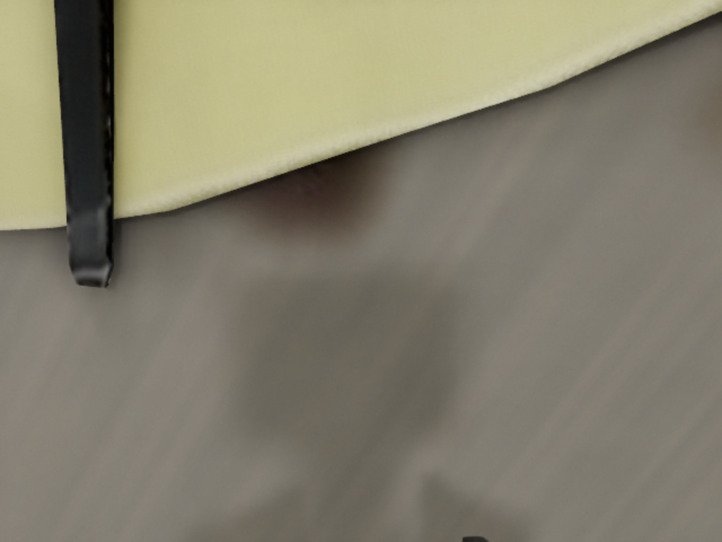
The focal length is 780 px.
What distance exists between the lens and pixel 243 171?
0.14m

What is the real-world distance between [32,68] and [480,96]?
7.8cm

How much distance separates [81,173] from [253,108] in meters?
0.03

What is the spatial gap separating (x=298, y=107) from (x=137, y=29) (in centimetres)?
3.0

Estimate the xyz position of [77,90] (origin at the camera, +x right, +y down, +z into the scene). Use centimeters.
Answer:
(-4.8, -3.1, 13.2)

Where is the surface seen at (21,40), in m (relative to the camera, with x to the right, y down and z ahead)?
(-0.058, -0.039, 0.132)

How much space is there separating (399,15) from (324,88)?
0.02 meters

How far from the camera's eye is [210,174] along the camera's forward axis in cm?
14.0

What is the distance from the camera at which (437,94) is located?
13.6cm

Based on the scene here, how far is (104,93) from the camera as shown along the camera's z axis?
132 millimetres

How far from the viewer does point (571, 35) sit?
0.13 metres

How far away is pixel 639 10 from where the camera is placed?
128 millimetres

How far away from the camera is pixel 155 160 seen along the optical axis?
13.9 centimetres

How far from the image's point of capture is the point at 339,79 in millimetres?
135
